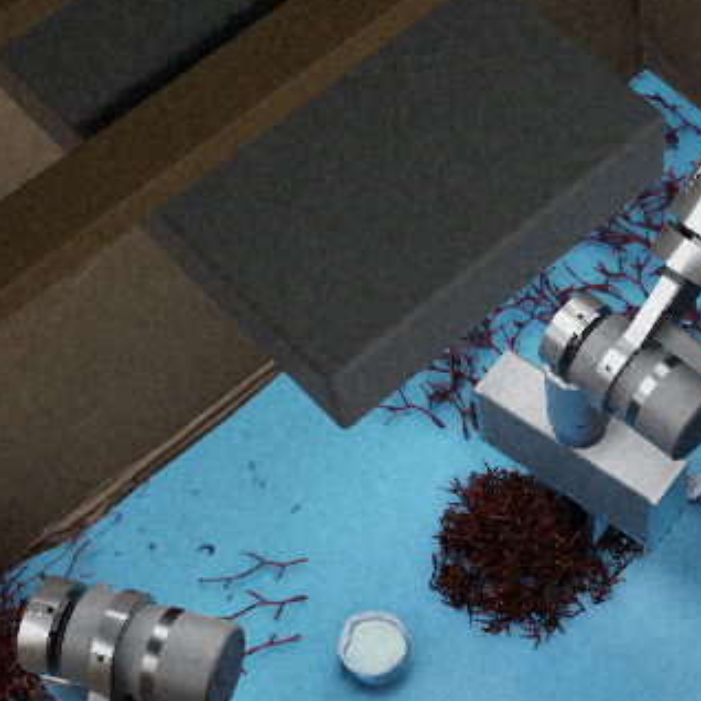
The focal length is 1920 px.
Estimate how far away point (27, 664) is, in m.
1.105
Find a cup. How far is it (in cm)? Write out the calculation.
Pixel: (378, 655)
Edges: (358, 676), (390, 613)
Apparent size = sqrt((390 - 358)^2 + (676 - 613)^2) = 71 px
Real size ≈ 5.6 cm
Depth = focal length * real size / apparent size = 1920 * 5.6 / 71 = 151.4 cm
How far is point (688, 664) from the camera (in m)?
1.530
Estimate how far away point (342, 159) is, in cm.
86.4
